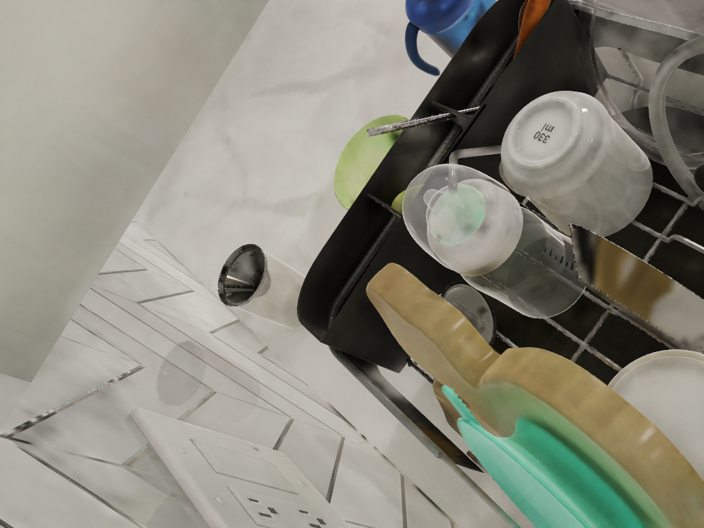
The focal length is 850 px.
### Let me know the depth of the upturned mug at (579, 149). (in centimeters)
55.5

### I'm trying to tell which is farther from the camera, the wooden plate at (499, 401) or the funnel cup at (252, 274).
funnel cup

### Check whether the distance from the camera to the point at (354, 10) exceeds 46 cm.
yes

